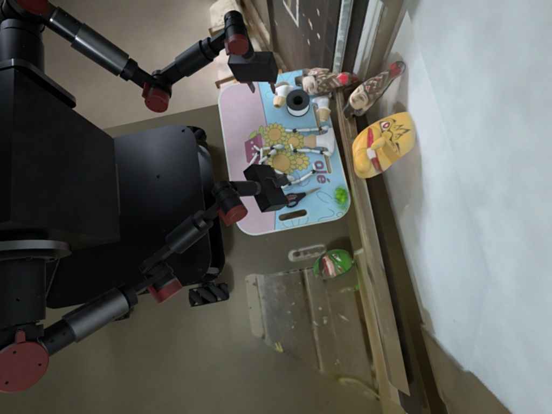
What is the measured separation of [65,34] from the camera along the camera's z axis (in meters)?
0.705

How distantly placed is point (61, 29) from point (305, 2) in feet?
2.643

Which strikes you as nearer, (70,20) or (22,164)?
(22,164)

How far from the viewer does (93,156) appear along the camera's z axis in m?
0.736

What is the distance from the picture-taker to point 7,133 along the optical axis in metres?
0.524

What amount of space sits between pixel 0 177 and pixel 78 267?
1.851ft

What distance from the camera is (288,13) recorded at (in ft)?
4.257

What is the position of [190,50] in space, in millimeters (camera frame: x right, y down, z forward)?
(-233, -423, 816)

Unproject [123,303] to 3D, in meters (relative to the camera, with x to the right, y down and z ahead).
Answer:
(-0.352, 0.223, 0.694)

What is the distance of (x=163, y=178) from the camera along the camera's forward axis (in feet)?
3.349

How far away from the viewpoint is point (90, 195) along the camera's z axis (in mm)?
694

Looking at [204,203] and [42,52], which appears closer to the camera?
[42,52]

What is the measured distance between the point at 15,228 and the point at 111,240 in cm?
23.0

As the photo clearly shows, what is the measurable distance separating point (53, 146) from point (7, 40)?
262mm

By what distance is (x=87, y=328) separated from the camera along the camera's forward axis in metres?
0.636

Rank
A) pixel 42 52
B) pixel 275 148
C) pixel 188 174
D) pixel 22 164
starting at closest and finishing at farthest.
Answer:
pixel 22 164
pixel 42 52
pixel 188 174
pixel 275 148

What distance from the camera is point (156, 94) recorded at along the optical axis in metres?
0.830

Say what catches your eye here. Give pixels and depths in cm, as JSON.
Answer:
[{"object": "yellow mask", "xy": [398, 128], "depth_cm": 87.3}]
